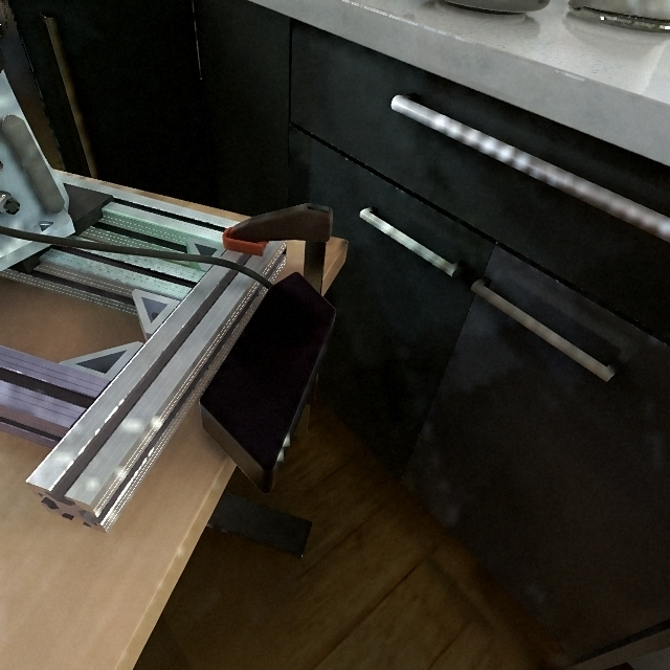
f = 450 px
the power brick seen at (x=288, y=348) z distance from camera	31 centimeters
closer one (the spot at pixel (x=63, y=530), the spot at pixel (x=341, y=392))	the spot at pixel (x=63, y=530)
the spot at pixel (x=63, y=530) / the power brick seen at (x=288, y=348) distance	17 centimeters
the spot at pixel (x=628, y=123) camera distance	36 centimeters
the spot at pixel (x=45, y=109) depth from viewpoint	75 centimeters
